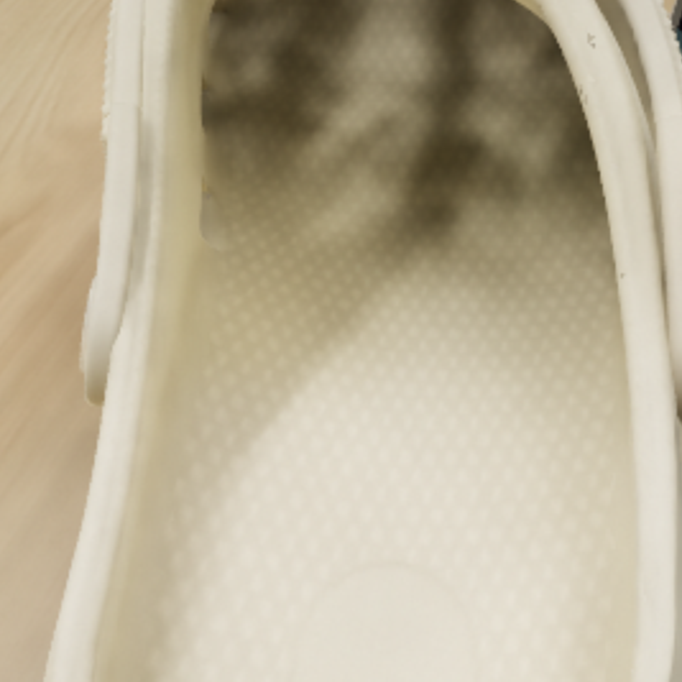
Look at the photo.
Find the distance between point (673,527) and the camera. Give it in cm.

Roughly 15.1 centimetres.

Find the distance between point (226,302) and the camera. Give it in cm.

Roughly 21.7 centimetres.

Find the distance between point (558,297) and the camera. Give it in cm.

Roughly 22.8 centimetres.

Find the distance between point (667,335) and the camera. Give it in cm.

Roughly 16.8 centimetres.

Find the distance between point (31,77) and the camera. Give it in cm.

Roughly 33.5 centimetres.

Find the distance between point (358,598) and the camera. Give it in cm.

Roughly 17.6 centimetres.

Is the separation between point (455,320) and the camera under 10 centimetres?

No.

